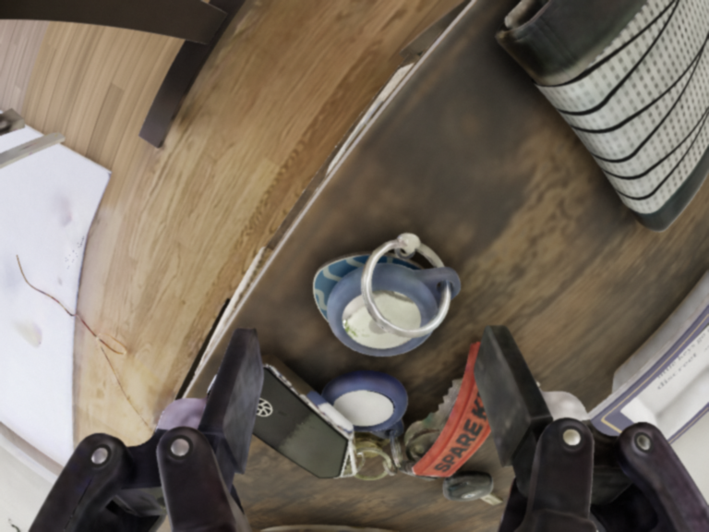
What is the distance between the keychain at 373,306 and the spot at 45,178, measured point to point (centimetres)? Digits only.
130.5
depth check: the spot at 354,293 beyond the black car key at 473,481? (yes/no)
no
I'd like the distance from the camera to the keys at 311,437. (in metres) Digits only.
0.133
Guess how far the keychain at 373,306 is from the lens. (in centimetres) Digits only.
9.6
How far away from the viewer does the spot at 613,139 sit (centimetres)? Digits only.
7.0
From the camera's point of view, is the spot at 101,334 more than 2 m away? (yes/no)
no
